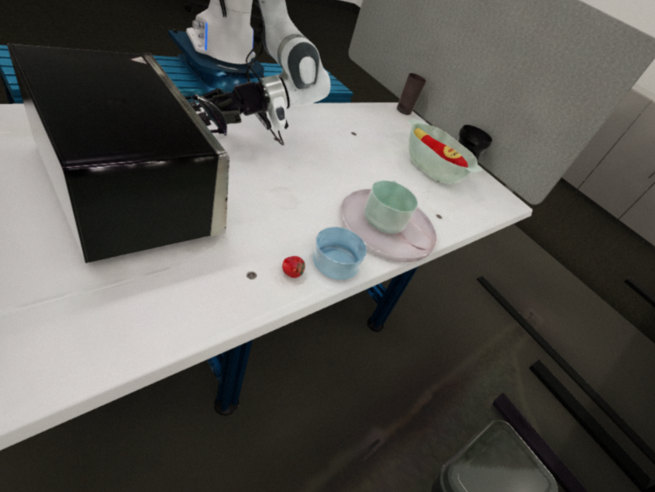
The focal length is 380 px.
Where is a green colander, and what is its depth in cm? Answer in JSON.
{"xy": [434, 169], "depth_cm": 125.3}
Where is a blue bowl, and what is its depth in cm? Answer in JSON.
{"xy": [344, 246], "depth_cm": 89.5}
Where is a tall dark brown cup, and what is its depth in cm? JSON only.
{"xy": [408, 95], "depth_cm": 157.4}
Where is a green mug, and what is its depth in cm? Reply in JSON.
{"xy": [376, 202], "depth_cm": 94.4}
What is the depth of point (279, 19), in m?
0.962
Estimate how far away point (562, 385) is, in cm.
160.6
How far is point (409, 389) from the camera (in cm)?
137.1
